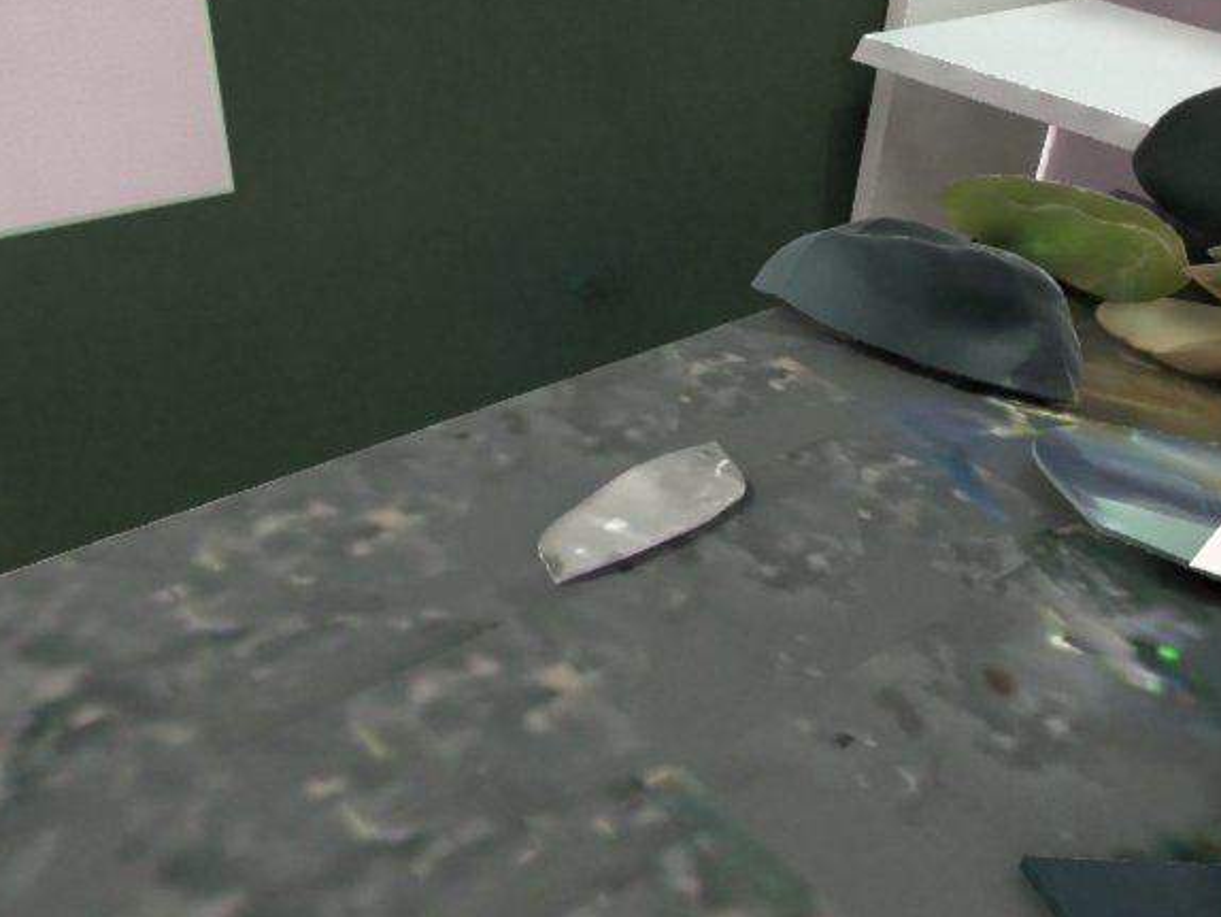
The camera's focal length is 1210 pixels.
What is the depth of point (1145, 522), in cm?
38.4
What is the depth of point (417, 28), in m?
0.62
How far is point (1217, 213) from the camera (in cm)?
57.9
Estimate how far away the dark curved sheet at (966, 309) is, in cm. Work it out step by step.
Actual size ≈ 12.9 cm
Opposite edges: (787, 245), (1080, 350)
Size in pixels = √((1080 - 787)² + (350 - 245)²) = 311 px
Distance from the camera = focal length × actual size / size in pixels = 1210 × 12.9 / 311 = 50.2 cm
